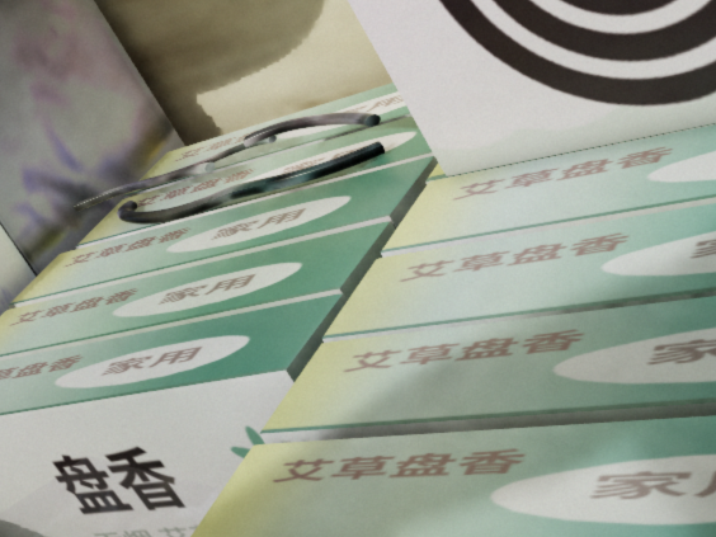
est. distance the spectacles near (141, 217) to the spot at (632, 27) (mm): 171
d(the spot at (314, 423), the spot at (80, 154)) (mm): 207
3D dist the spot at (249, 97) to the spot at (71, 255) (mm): 81
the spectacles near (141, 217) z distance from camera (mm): 404
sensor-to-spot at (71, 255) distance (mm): 420
